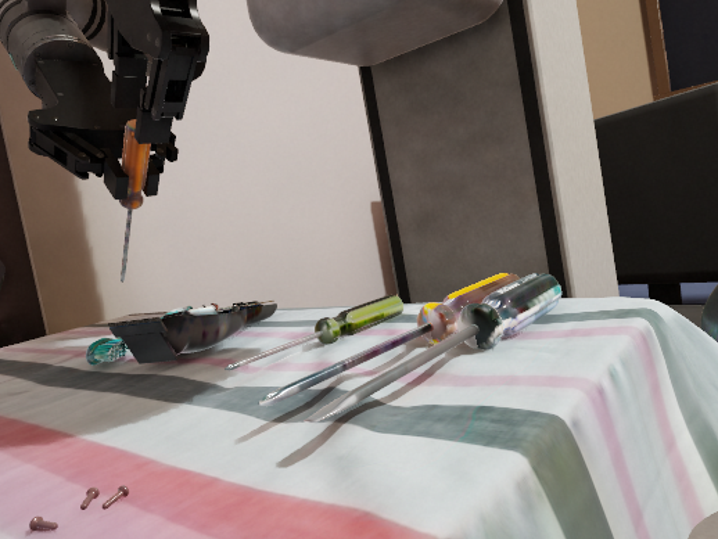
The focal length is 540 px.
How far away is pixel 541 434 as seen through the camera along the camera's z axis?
0.156 metres

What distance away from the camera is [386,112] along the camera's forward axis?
2.079 feet

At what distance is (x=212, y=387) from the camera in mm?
283

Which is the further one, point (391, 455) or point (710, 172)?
point (710, 172)

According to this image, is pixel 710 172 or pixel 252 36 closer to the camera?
pixel 710 172

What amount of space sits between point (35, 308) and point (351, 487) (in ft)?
4.312

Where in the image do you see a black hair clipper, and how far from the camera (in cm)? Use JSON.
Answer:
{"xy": [222, 324], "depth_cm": 38.1}

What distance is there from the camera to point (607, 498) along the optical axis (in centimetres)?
16.9

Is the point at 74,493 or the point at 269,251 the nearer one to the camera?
the point at 74,493

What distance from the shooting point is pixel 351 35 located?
1.602ft

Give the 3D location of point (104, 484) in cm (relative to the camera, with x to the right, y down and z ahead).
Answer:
(-8.2, 6.9, 18.4)

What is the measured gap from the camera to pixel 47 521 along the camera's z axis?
0.160 meters

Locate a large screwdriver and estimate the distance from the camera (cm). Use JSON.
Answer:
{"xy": [430, 315], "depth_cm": 26.7}

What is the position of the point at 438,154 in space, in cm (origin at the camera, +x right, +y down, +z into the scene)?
(8.9, -12.9, 59.9)

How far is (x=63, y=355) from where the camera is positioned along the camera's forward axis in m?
0.462

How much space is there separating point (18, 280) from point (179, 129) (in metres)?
0.557

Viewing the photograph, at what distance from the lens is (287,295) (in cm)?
176.6

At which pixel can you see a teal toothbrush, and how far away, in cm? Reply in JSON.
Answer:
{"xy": [99, 349], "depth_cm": 38.5}

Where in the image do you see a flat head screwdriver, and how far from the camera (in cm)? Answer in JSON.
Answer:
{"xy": [474, 319], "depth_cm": 24.4}

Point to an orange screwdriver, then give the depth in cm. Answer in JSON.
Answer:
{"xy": [135, 198], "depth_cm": 36.6}

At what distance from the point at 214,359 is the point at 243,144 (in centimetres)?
143.0
